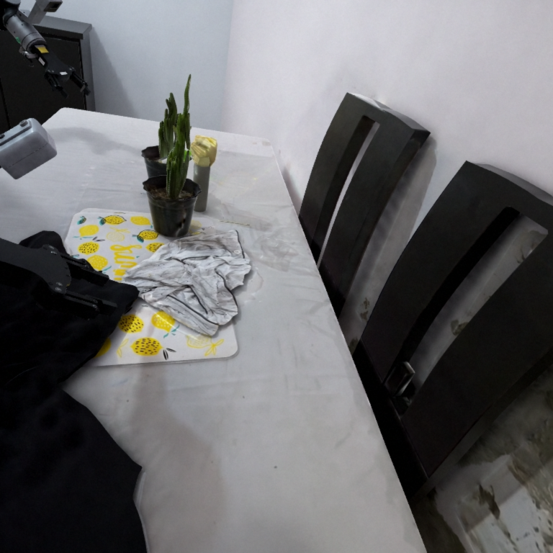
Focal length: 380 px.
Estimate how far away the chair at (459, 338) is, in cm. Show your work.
Actual span ≈ 30.6 cm
Edges: (381, 290), (531, 383)
Span in the image = √((531 − 381)² + (383 − 290)²) = 176 px
Distance = focal length × actual span / span in the image = 380 × 30.6 / 176 = 66.1 cm
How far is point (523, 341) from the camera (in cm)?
50.8
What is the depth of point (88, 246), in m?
0.741
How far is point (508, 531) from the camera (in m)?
0.613
